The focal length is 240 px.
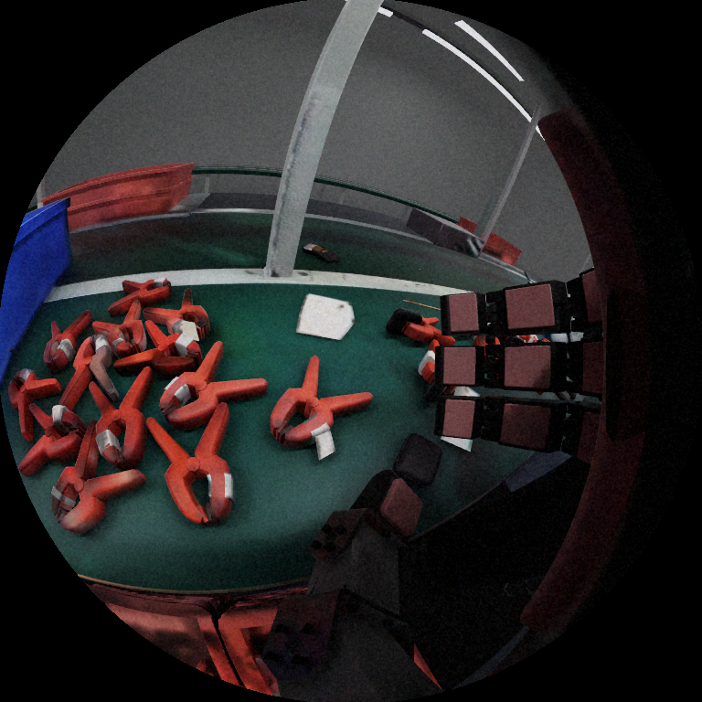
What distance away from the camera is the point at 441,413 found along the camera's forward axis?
0.146 m

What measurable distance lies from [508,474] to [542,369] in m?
0.142

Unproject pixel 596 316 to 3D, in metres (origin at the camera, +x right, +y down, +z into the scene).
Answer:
(0.113, -0.016, 0.070)

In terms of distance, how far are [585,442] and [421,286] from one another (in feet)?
1.319

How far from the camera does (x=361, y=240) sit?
549 millimetres

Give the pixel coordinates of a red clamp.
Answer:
(140, 292)

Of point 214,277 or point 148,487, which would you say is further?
point 214,277

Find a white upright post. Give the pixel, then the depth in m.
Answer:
(292,202), 0.245 m

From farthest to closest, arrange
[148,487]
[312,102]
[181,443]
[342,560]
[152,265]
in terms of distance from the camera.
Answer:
[152,265] > [312,102] > [181,443] > [148,487] > [342,560]

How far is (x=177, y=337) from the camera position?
0.565ft

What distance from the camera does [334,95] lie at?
0.524 feet

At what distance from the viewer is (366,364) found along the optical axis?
0.241 metres

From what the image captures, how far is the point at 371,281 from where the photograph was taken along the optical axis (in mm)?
384

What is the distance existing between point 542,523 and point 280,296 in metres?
0.434

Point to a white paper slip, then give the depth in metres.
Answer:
(333,318), 0.276 metres

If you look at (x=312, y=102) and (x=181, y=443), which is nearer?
(x=181, y=443)

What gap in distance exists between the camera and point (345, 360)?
0.236 m

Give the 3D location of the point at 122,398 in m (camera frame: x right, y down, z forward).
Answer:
(-0.182, 0.038, 0.130)

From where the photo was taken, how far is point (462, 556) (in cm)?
27.1

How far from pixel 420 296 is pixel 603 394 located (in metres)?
0.415
